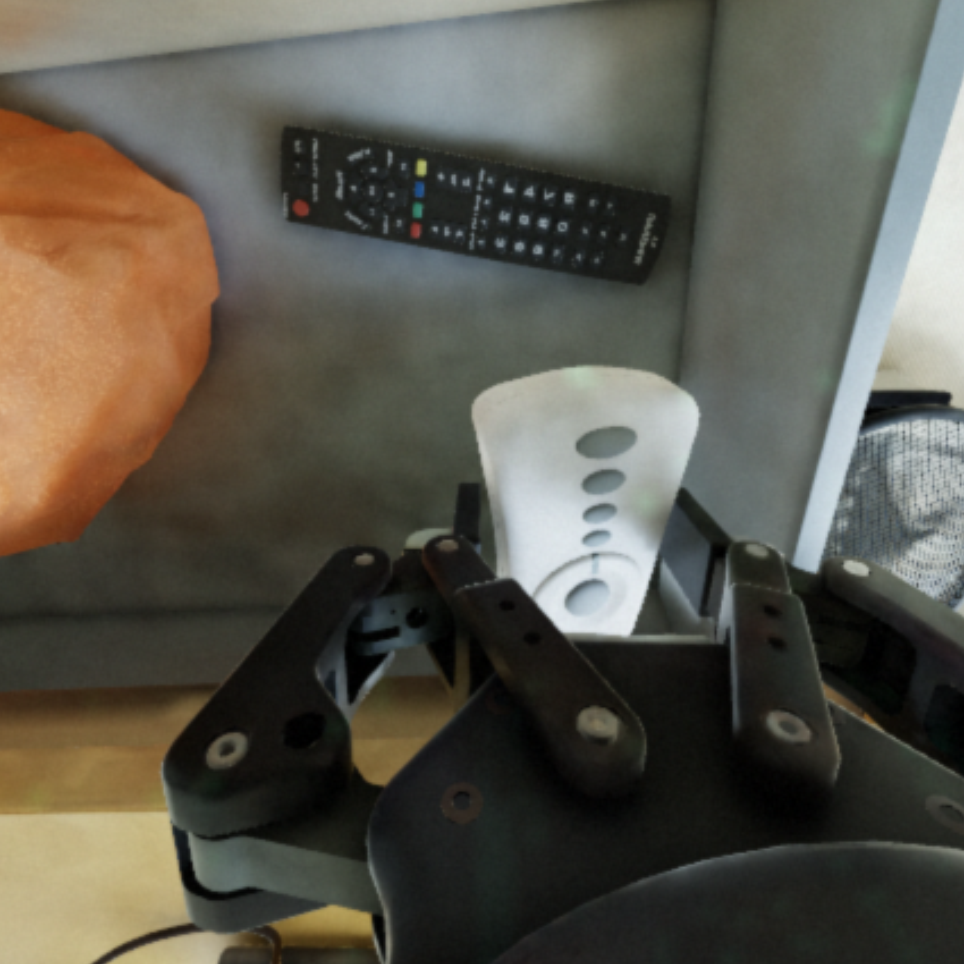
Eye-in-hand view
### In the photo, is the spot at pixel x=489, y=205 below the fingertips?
No

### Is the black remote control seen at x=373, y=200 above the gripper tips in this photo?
Yes

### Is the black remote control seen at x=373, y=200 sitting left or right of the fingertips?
Left

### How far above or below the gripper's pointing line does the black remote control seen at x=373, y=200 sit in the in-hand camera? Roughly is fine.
Up: 11 centimeters

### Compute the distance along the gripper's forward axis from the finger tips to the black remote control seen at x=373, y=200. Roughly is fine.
Around 14 centimeters

